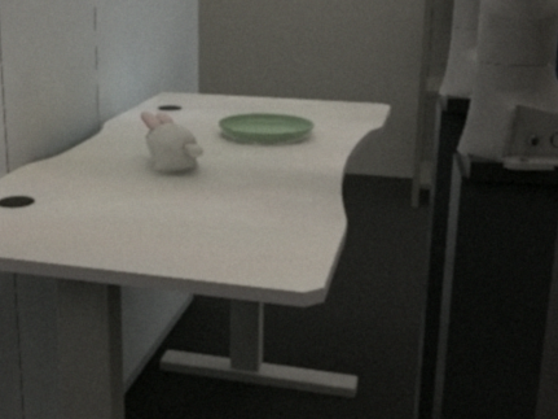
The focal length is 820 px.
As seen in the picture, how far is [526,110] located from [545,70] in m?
0.064

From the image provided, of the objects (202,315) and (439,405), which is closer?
(439,405)

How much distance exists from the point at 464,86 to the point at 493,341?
1.944 feet

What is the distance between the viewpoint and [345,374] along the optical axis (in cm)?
233.0

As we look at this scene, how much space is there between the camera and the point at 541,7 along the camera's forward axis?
116.5cm

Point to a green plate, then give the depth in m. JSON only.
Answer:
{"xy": [240, 125], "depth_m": 1.798}

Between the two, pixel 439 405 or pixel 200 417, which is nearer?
pixel 439 405

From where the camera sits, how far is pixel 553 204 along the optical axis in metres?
1.222

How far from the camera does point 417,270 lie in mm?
3066

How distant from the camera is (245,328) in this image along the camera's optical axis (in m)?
2.222

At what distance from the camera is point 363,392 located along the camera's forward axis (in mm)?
2243

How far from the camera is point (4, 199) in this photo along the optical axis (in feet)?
4.150

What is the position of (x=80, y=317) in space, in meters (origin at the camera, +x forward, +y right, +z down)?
(1.134, -0.275, 0.149)

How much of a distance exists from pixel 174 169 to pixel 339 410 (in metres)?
0.981

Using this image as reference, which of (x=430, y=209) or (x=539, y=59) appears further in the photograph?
(x=430, y=209)

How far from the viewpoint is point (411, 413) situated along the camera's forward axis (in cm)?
215.8

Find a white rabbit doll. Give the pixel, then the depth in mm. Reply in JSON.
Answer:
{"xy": [168, 142], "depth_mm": 1415}

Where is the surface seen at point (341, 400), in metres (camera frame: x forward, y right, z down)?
(2.201, 0.159, 0.495)

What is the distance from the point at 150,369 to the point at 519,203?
4.495 feet
